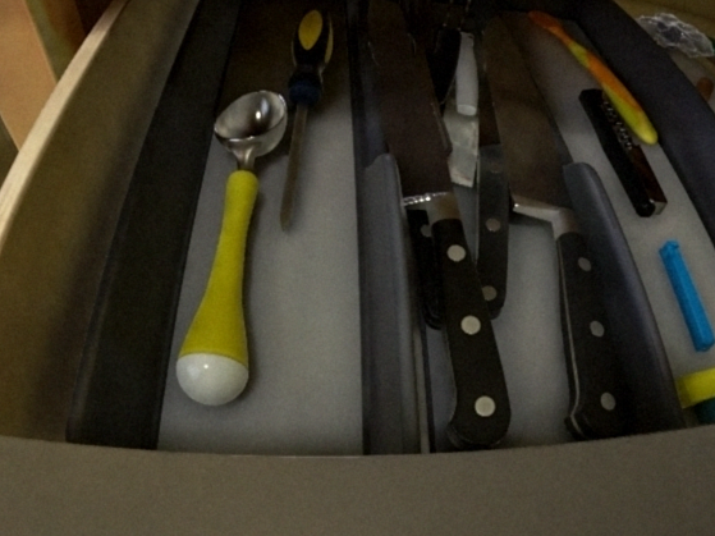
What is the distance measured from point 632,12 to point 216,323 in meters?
0.550

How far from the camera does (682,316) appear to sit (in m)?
0.235

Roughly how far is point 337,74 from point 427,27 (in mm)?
82

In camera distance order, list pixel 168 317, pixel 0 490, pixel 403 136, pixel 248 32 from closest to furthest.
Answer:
pixel 0 490 < pixel 168 317 < pixel 403 136 < pixel 248 32

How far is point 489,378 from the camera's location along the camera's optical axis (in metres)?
0.188

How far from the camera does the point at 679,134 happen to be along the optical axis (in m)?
0.303

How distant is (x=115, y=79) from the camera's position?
8.62 inches

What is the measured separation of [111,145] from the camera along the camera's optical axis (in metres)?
0.220

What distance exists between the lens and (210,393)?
183 mm

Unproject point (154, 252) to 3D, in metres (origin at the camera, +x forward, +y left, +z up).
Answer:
(0.218, 0.090, 0.007)

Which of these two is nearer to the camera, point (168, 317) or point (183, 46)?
point (168, 317)

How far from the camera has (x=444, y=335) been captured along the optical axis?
205 millimetres

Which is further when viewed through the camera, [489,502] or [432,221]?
[432,221]

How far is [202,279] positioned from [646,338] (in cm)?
20.0

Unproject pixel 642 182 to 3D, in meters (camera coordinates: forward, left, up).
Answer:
(0.274, -0.169, 0.052)

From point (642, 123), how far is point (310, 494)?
14.12 inches

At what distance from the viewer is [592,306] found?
0.704ft
